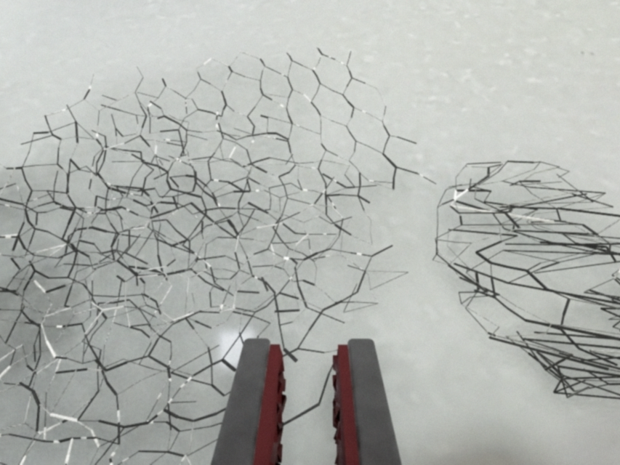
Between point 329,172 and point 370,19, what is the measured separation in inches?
4.85

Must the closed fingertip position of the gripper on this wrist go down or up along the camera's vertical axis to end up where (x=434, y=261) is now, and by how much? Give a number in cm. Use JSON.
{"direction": "up", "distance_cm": 2.0}

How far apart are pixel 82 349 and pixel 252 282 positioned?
0.056m

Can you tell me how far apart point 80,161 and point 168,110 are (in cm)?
4.5

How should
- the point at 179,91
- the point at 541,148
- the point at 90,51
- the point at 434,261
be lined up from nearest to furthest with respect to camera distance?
the point at 434,261 → the point at 541,148 → the point at 179,91 → the point at 90,51

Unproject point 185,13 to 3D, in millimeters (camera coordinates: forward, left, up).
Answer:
(264, 71, 125)

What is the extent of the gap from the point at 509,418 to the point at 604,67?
195 mm

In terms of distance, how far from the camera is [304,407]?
0.133m

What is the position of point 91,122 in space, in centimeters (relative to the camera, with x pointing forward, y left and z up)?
(20.7, 9.8, 4.9)

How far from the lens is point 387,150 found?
196mm

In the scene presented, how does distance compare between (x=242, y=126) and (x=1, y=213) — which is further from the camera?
(x=242, y=126)

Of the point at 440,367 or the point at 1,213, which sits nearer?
the point at 440,367

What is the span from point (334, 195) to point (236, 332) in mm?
62

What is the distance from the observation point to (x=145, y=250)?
0.166 meters

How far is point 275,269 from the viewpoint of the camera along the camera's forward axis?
16.1 centimetres

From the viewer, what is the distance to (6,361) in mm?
141

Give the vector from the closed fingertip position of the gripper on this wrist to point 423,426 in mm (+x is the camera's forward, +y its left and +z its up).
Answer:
(31, -32, -24)

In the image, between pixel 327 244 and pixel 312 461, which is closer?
pixel 312 461

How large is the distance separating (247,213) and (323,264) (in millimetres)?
37

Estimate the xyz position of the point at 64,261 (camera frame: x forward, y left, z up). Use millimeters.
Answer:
(163, 86, -10)

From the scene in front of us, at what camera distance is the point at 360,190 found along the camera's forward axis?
0.599 feet

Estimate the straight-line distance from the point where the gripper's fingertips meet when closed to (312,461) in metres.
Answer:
0.041

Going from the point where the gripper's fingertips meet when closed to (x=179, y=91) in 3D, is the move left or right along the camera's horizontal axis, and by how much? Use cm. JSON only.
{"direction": "left", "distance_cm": 6.2}

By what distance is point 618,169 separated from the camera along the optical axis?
0.189m

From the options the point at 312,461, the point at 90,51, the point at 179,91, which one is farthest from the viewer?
the point at 90,51

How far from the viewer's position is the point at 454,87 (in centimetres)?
22.3

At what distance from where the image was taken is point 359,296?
154 mm
